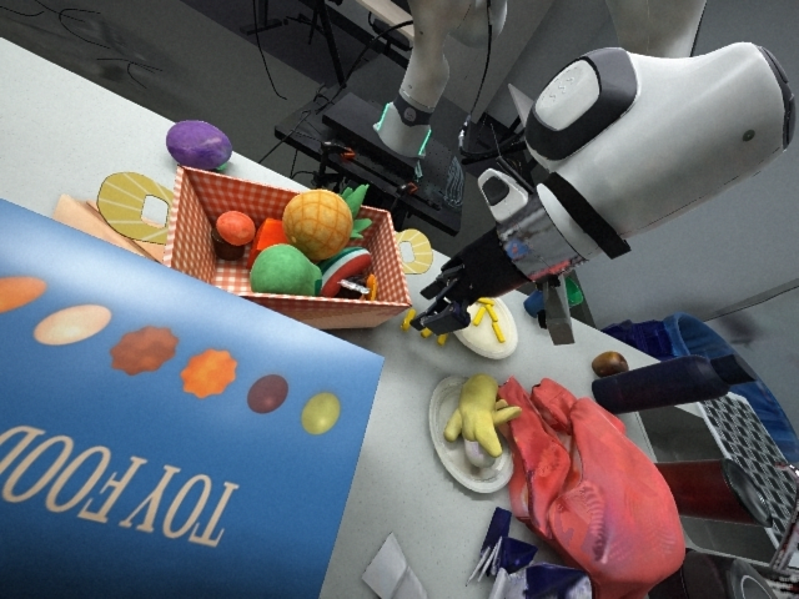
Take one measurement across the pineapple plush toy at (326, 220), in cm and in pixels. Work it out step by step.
Actual size ≈ 7.9 cm
Endpoints: (324, 189), (330, 256)
Size in pixels = sqrt((330 - 324)^2 + (256 - 189)^2) = 67 px
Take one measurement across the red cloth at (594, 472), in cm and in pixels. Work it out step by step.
Actual size ≈ 19.2 cm
Endpoints: (528, 528), (631, 441)
Size in pixels = sqrt((631 - 528)^2 + (528 - 441)^2) = 135 px
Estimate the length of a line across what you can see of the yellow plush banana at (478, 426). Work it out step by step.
Actual size ≈ 10.3 cm
Endpoints: (465, 453), (498, 387)
Size in pixels = sqrt((498 - 465)^2 + (453 - 387)^2) = 74 px
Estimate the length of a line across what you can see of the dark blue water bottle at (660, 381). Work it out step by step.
Actual size ≈ 7.6 cm
Endpoints: (657, 363), (664, 406)
Size in pixels = sqrt((664 - 657)^2 + (406 - 363)^2) = 44 px
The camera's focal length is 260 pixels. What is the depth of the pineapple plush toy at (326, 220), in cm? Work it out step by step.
Distance = focal length * actual size / size in pixels = 260 * 7.9 / 67 = 30.7 cm
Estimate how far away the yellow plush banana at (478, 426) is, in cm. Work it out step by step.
Distance = focal length * actual size / size in pixels = 260 * 10.3 / 74 = 36.2 cm
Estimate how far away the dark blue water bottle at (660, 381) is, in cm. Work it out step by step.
Distance = focal length * actual size / size in pixels = 260 * 7.6 / 44 = 44.9 cm
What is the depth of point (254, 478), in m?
0.12
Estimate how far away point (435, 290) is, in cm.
40.9
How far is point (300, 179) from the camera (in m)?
1.81
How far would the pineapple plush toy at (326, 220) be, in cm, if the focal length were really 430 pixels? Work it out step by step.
Distance = focal length * actual size / size in pixels = 430 * 7.9 / 67 = 50.7 cm
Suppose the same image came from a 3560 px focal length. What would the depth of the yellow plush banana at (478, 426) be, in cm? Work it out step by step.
Distance = focal length * actual size / size in pixels = 3560 * 10.3 / 74 = 495.5 cm
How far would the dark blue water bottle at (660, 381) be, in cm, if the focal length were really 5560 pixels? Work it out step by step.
Distance = focal length * actual size / size in pixels = 5560 * 7.6 / 44 = 960.4 cm
